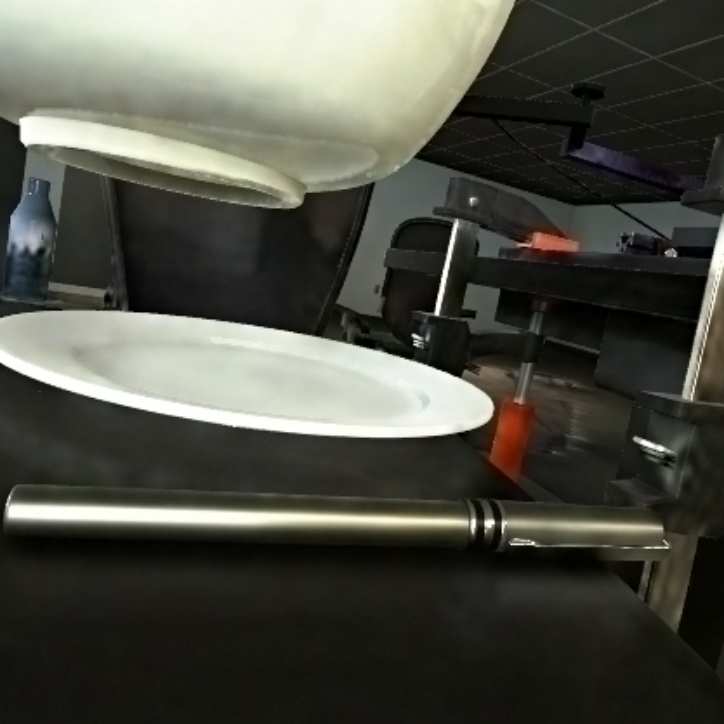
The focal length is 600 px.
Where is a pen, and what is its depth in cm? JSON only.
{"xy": [414, 528], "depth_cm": 12.3}
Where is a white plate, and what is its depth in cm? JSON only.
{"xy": [240, 367], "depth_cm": 26.4}
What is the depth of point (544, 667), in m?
0.096
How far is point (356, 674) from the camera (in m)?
0.086
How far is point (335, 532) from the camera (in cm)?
11.7
